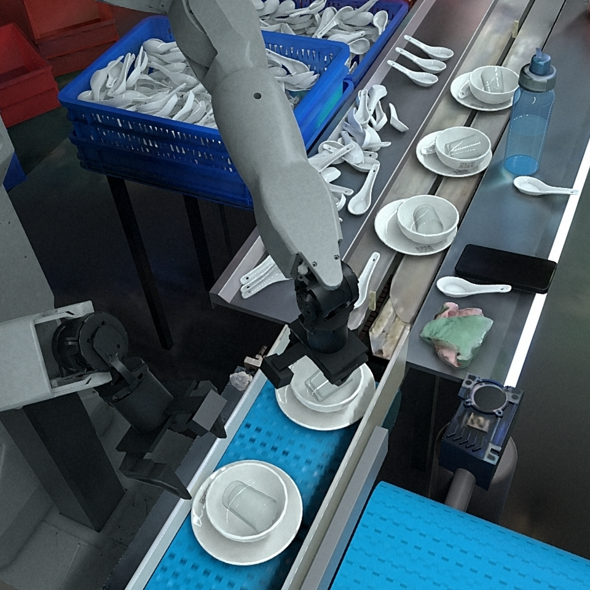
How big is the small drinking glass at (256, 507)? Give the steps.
True span ~ 7.8 cm
Endpoints: (228, 486), (273, 521)
Span in pixels = sqrt((273 - 228)**2 + (521 - 486)**2) = 57 px
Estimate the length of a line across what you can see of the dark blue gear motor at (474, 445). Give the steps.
True span ~ 12.3 cm
Endpoints: (437, 435), (517, 458)
Span in pixels = sqrt((517 - 437)**2 + (458 - 435)**2) = 83 px
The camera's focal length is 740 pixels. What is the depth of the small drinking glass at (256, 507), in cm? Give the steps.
Depth = focal length * true span / span in pixels = 740 * 7.8 / 57 = 101.3 cm
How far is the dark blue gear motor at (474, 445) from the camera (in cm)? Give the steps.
Depth = focal length * true span / span in pixels = 740 * 12.3 / 83 = 109.7 cm
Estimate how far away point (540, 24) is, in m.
1.933
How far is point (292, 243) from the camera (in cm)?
91.6
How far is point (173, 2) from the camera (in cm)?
105.8
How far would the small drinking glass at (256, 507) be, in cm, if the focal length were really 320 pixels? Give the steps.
Depth = focal length * true span / span in pixels = 320 * 7.8 / 57 = 43.8 cm
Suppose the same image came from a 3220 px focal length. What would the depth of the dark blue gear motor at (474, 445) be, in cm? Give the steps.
Depth = focal length * true span / span in pixels = 3220 * 12.3 / 83 = 477.2 cm
